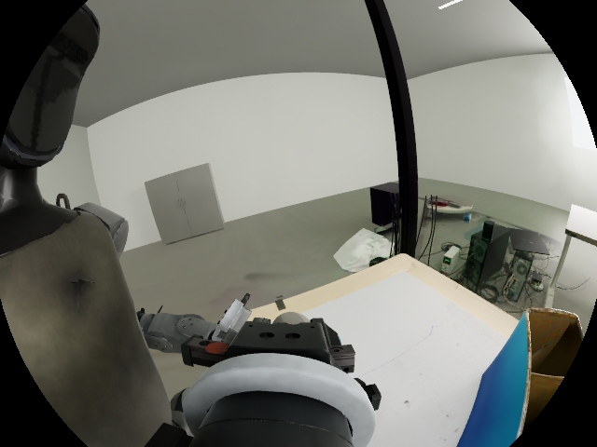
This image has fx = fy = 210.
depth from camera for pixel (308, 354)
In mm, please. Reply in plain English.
Looks like 62 mm.

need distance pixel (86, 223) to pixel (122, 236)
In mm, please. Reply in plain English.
Close to 85 mm.

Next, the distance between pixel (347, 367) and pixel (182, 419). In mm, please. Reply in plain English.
Best guess: 365 mm.

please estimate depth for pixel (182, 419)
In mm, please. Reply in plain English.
Roughly 205 mm.

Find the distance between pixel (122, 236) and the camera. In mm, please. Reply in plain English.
The camera is 206 mm from pixel (122, 236).

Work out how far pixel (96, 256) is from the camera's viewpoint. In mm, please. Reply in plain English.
Looks like 123 mm.

